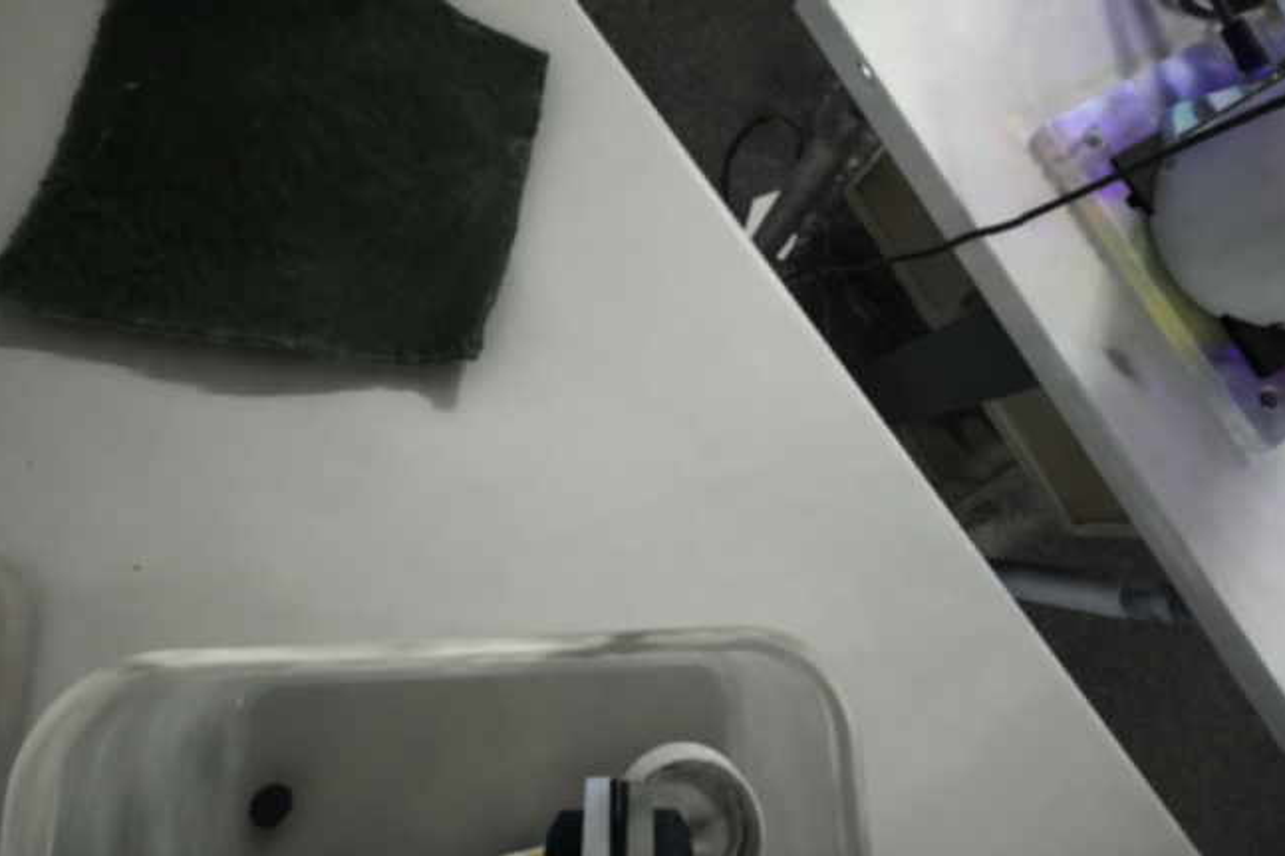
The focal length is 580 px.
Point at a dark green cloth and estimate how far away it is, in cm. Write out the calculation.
Pixel: (239, 215)
Edges: (59, 133), (522, 200)
Apparent size = √((522 - 59)² + (200 - 133)²) = 468 px
True size ≈ 14.4 cm
Distance = focal length × true size / apparent size = 580 × 14.4 / 468 = 17.8 cm
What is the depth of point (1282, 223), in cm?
32.3
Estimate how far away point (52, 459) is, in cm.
17.1
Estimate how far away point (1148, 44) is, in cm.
41.6
